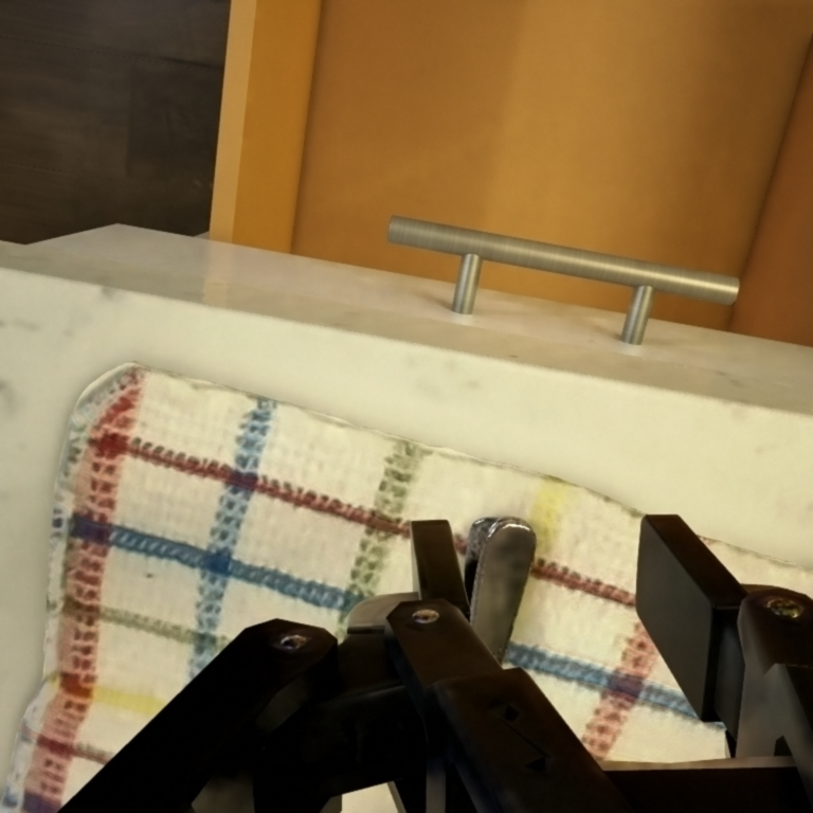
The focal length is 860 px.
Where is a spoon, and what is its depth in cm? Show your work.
Location: (517, 547)
Edge pixels: (475, 583), (522, 596)
Size in pixels = √((522 − 475)² + (596 − 583)²) = 49 px
Real size ≈ 1.5 cm
Depth = focal length × real size ÷ size in pixels = 860 × 1.5 ÷ 49 = 26.3 cm
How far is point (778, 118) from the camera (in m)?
0.629
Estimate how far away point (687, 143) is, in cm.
63.9
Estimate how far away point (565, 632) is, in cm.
26.3
